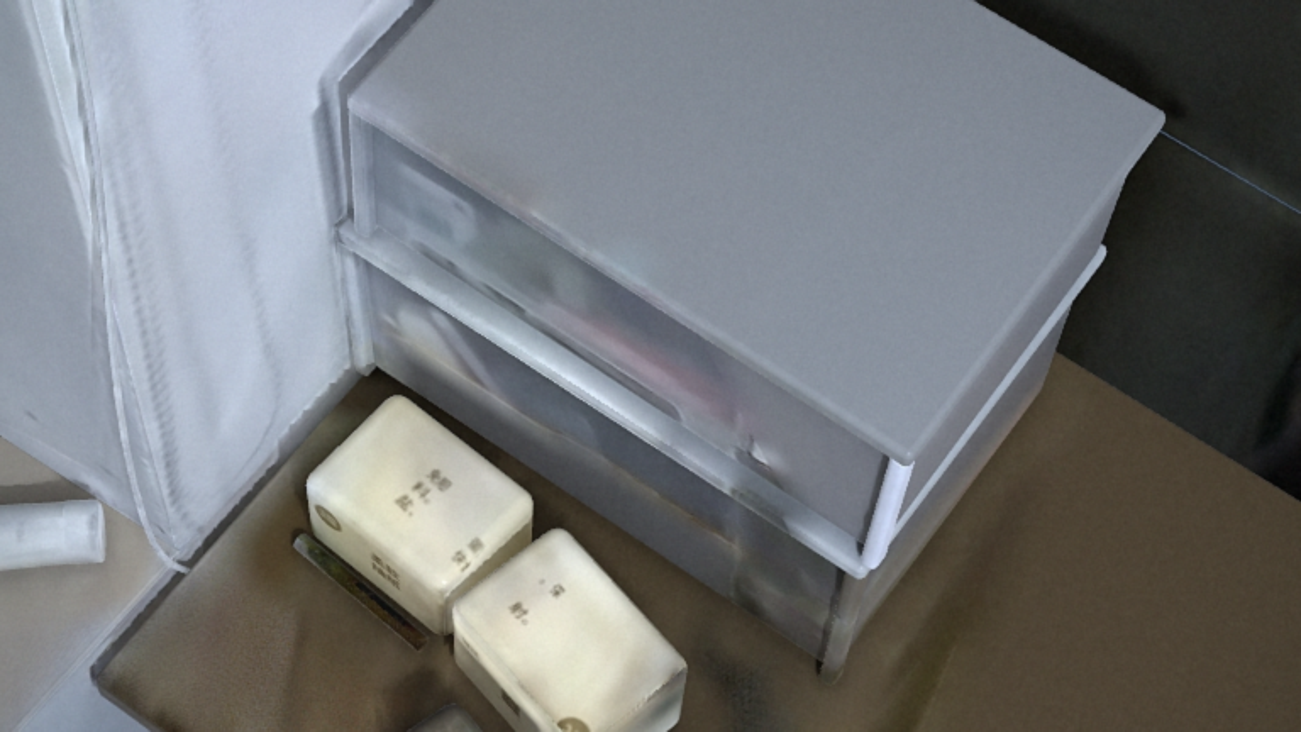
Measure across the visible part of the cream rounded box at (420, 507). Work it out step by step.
Physical span ~ 11.6 cm
Edges: (365, 576), (470, 447)
Apparent span = sqrt((470 - 365)**2 + (576 - 447)**2) = 166 px
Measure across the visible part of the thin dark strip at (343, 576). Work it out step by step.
Physical span ~ 11.8 cm
Edges: (296, 537), (425, 645)
Apparent span = sqrt((425 - 296)**2 + (645 - 537)**2) = 168 px
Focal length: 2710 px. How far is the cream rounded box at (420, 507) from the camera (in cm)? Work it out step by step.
Depth = focal length * physical span / apparent span = 2710 * 11.6 / 166 = 189.4 cm
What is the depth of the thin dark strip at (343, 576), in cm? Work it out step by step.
Depth = focal length * physical span / apparent span = 2710 * 11.8 / 168 = 190.3 cm
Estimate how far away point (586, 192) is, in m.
1.594
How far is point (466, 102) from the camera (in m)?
1.620
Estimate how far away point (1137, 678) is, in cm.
183.6
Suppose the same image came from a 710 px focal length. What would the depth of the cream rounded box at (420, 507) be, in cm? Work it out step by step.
Depth = focal length * physical span / apparent span = 710 * 11.6 / 166 = 49.6 cm
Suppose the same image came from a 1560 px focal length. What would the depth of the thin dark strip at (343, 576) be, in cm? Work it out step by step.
Depth = focal length * physical span / apparent span = 1560 * 11.8 / 168 = 109.6 cm
